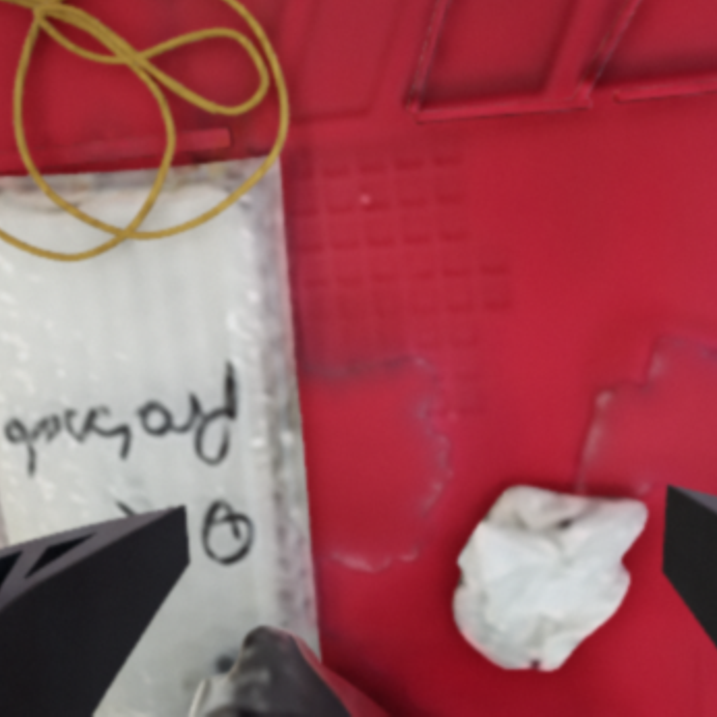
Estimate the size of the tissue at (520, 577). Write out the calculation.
Actual size ≈ 4.1 cm
Edge pixels: (462, 570), (627, 590)
Size in the image = √((627 − 462)² + (590 − 570)²) = 166 px
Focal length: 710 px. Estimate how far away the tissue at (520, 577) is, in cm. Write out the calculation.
Distance from the camera = focal length × actual size / size in the image = 710 × 4.1 / 166 = 17.5 cm
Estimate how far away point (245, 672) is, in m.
0.16
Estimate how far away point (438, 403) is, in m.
0.18
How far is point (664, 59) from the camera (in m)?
0.15
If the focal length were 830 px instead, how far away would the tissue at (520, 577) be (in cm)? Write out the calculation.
Distance from the camera = focal length × actual size / size in the image = 830 × 4.1 / 166 = 20.5 cm
